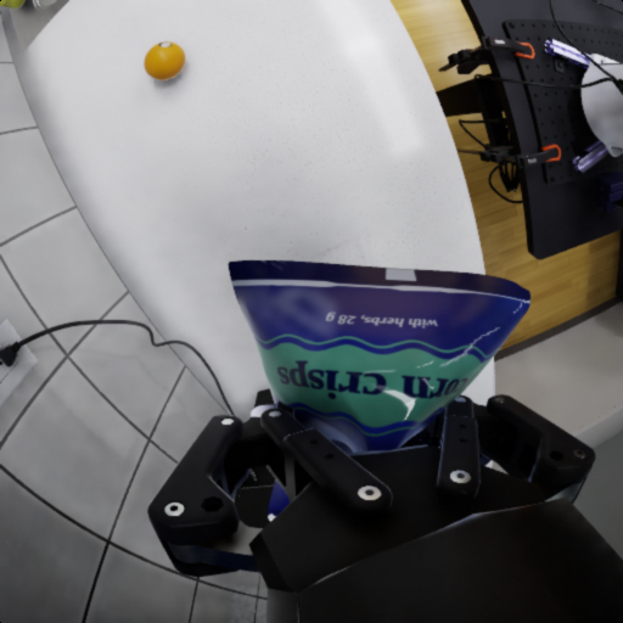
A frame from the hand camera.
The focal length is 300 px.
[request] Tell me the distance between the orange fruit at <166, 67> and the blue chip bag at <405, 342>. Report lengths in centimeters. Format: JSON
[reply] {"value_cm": 44.5}
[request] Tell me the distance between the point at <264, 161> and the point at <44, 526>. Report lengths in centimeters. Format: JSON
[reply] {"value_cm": 58.8}
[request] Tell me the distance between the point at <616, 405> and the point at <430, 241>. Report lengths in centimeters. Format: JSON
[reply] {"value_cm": 160.1}
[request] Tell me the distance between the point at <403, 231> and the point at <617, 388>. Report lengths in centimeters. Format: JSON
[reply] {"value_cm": 170.6}
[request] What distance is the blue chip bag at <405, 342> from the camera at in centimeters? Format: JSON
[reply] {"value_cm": 10.3}
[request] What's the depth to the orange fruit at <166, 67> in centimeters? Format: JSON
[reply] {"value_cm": 28.0}
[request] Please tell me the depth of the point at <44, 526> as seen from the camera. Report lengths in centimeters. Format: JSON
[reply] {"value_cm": 20.2}
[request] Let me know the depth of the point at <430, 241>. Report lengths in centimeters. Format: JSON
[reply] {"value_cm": 45.1}
